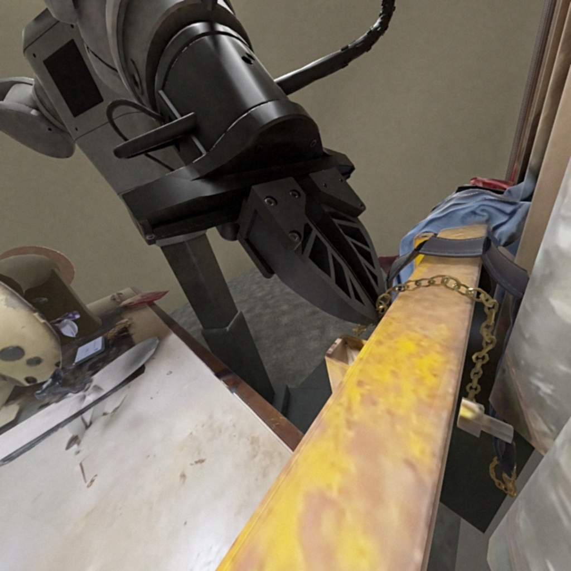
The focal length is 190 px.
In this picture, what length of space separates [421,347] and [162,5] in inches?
7.18

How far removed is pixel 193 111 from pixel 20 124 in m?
0.675

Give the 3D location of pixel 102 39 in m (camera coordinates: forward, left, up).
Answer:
(0.127, 0.120, 0.162)

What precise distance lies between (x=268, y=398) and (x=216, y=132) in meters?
0.955

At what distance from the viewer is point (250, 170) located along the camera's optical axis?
9.5cm

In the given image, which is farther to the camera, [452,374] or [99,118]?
[99,118]

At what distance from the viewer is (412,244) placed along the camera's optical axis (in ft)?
0.597

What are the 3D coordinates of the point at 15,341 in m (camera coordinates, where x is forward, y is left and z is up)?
(0.278, 0.390, -0.081)

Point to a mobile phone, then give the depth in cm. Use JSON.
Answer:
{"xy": [81, 356], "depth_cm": 44.7}

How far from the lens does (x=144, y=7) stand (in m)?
0.089

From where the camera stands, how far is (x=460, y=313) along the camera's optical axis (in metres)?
0.077

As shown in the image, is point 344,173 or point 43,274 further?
point 43,274

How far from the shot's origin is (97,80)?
0.349 m

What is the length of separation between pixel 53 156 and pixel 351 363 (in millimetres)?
820

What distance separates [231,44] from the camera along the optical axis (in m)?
0.092

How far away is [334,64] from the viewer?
10.7 centimetres

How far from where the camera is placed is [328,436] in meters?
0.051

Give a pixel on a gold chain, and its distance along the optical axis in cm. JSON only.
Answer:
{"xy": [483, 330], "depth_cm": 8.5}

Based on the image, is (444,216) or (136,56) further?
(444,216)
